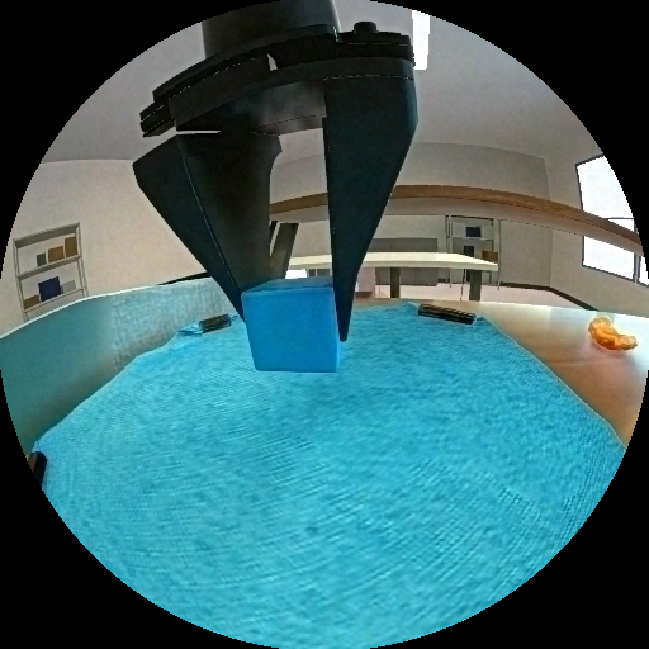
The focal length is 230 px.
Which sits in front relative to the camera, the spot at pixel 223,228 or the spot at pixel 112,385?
the spot at pixel 223,228
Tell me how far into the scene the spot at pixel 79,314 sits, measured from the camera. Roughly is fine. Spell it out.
thirteen centimetres
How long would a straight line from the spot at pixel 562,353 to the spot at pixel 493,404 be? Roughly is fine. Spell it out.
ten centimetres
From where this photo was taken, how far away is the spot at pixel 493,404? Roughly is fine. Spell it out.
seven centimetres
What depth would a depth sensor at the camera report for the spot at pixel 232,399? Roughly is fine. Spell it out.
ten centimetres
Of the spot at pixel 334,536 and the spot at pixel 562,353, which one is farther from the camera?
the spot at pixel 562,353
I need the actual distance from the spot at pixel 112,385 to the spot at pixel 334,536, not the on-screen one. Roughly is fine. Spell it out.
seventeen centimetres
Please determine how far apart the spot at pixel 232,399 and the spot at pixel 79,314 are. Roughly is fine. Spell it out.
twenty-one centimetres
